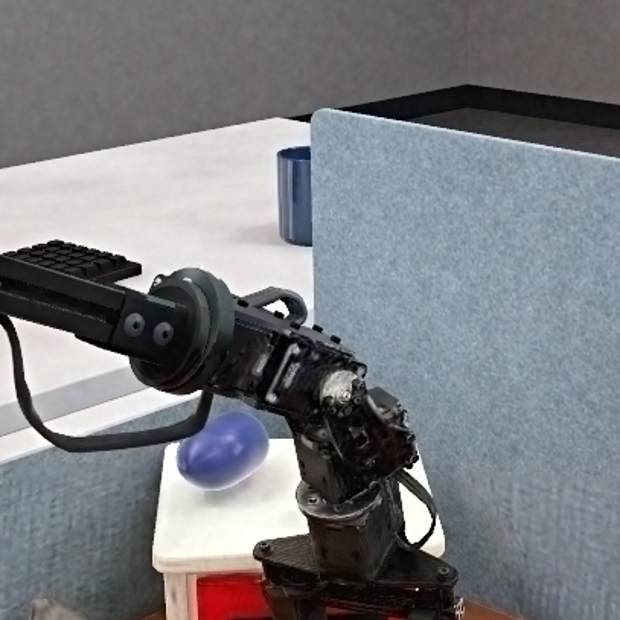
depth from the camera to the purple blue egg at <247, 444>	82.3 centimeters
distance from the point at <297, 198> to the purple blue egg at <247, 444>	77.7 centimeters
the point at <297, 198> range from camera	157.6 centimeters
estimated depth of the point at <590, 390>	83.1 centimeters
